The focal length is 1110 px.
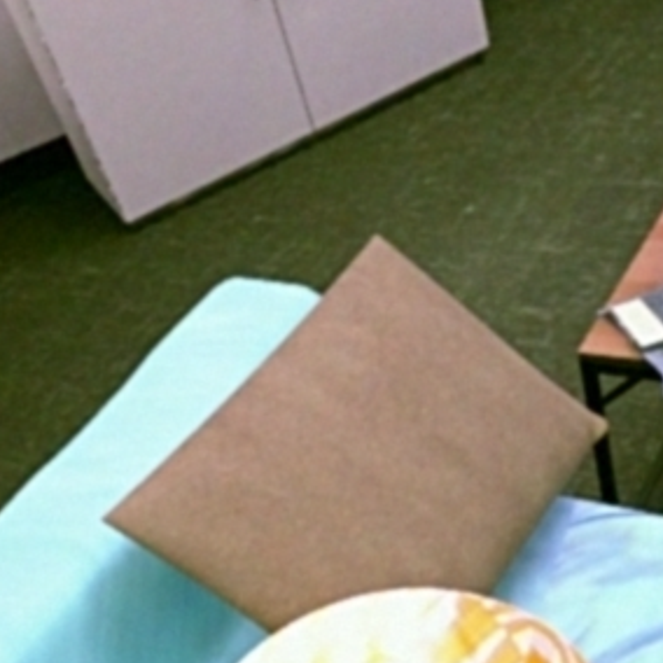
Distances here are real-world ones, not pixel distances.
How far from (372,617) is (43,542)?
0.355 m

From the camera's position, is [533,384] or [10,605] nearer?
[10,605]

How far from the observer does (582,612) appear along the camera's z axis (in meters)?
1.104

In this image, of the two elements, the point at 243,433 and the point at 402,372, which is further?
the point at 402,372

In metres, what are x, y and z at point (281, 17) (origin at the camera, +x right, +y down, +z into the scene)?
(-0.134, -0.826, 3.129)

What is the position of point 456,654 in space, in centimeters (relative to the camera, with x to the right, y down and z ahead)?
(9.7, 25.1, 84.3)

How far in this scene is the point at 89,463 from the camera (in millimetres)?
1134

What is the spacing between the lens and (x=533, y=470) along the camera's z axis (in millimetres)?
1138

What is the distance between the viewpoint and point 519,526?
1.109 m

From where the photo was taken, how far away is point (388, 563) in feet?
3.319

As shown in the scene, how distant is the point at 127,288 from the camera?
2955 millimetres

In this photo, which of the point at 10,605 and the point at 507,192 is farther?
the point at 507,192

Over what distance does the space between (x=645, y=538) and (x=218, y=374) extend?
19.23 inches

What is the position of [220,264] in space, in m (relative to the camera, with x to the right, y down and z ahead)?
(-0.285, -0.165, 2.914)

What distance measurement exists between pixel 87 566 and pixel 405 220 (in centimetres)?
191.7

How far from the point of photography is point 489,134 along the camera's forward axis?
10.103 feet

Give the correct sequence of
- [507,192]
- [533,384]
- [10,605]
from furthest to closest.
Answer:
1. [507,192]
2. [533,384]
3. [10,605]

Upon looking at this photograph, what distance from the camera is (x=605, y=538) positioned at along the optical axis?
117.9cm

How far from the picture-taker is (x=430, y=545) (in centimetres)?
103.6

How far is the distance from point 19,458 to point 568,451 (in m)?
1.589

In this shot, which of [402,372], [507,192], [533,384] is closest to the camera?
[402,372]

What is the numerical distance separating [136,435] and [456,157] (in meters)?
2.024

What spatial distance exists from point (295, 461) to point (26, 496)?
296 millimetres
